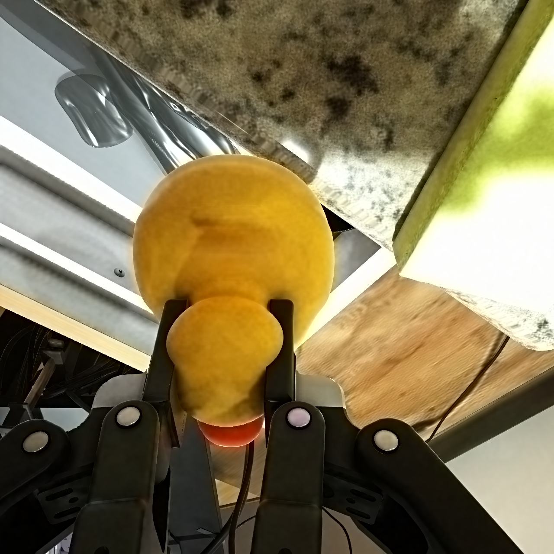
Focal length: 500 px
Looking at pixel (x=460, y=325) and the yellow duck toy at (x=235, y=225), what sits nearer the lens is the yellow duck toy at (x=235, y=225).
The estimated depth of pixel (x=364, y=415) from the camera is 1.699 metres.
In terms of distance to the camera, between pixel (x=445, y=451) and pixel (x=480, y=251) the larger belongs to pixel (x=445, y=451).
Comparing pixel (x=127, y=503) with pixel (x=203, y=466), the object at greater depth is pixel (x=203, y=466).
From the look of it, pixel (x=426, y=254) is 0.196 metres from the camera.
A string stretched from pixel (x=364, y=415) to the yellow duck toy at (x=235, y=225) would measure 1.676 metres.
